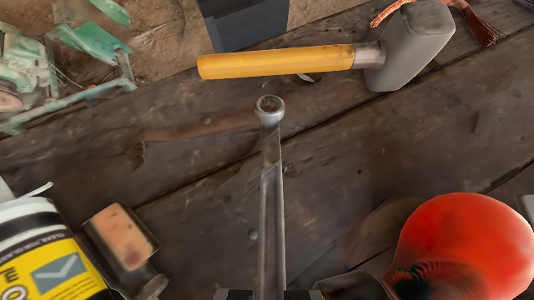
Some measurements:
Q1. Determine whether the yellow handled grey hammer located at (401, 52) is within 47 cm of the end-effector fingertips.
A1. Yes

